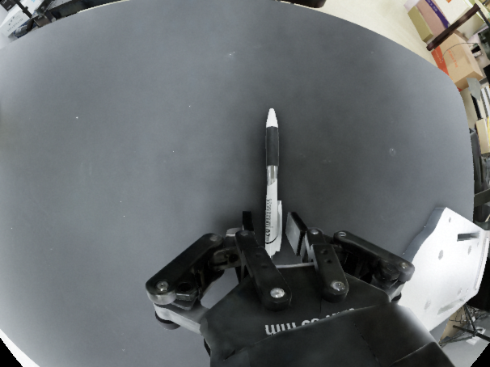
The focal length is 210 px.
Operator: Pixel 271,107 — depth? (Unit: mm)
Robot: About 190 millimetres
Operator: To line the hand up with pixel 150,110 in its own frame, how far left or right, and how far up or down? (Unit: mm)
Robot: Left by 112 millimetres, then up by 99 millimetres
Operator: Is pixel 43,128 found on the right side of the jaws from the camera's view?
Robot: No
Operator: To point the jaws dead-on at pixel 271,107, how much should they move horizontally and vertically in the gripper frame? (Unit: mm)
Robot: Right by 7 millimetres, then up by 98 millimetres
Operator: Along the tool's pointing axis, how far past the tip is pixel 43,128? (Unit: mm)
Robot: About 38 millimetres
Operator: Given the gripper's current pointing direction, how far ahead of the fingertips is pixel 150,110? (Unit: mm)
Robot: About 39 millimetres
